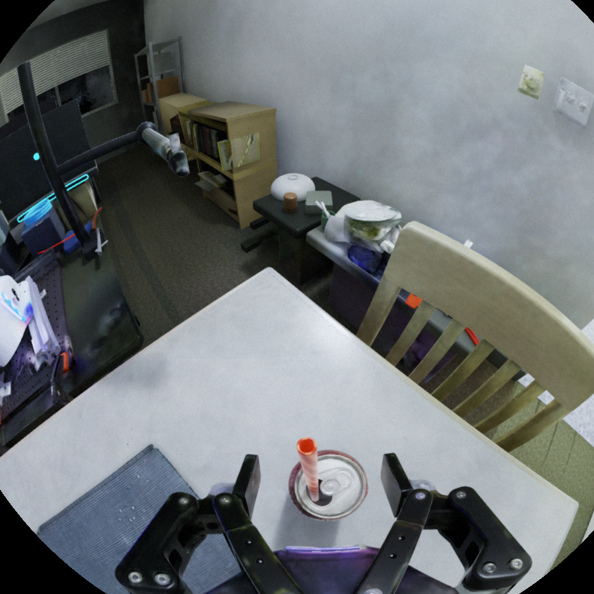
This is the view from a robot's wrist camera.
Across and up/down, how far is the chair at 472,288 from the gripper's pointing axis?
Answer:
right: 22.2cm, then up: 10.0cm
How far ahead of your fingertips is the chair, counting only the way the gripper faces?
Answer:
approx. 18.7cm
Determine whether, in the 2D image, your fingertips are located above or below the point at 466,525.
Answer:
above
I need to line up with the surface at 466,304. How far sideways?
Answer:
right: 22.0cm
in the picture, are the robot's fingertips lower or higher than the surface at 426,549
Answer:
higher
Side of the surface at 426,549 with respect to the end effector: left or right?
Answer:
right
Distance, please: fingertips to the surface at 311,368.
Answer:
approx. 21.5cm
